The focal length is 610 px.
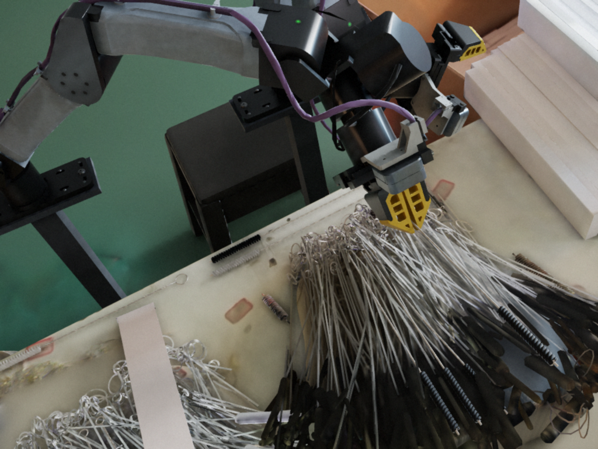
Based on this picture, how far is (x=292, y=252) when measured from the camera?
31.40 inches

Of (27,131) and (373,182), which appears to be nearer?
(373,182)

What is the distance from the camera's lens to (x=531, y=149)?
2.694 feet

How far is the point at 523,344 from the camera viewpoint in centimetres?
58.0

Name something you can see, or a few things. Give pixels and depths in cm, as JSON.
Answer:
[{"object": "flat cardboard packaging", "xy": [583, 52], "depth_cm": 83.8}, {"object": "long cardboard box", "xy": [159, 385], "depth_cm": 69.9}, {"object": "loose dark brush", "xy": [277, 310], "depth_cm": 77.2}]

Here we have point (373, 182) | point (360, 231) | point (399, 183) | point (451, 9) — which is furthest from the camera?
point (451, 9)

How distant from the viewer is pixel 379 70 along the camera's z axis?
0.619m

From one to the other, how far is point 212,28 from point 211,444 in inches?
17.12

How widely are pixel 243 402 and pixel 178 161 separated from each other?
798mm

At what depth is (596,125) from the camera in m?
0.822

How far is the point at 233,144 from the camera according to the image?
138.1cm

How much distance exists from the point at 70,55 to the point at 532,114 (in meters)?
0.608

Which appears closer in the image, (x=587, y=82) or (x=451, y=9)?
(x=587, y=82)

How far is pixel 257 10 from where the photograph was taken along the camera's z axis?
0.637m

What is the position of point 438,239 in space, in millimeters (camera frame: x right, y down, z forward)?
(172, 19, 747)

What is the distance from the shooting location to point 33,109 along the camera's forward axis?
767 mm

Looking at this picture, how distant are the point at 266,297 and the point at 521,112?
1.455 feet

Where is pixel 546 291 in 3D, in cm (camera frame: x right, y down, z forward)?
(29.0, 7.8, 70.9)
